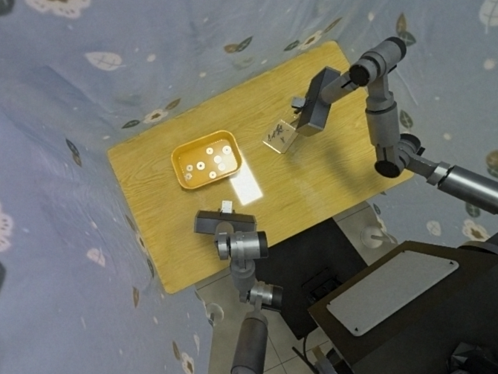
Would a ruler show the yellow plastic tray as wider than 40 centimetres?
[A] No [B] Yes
[A]
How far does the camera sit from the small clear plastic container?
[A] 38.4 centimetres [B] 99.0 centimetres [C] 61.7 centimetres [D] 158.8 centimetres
[B]
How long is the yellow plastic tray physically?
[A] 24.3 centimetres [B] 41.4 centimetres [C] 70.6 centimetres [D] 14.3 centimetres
[A]
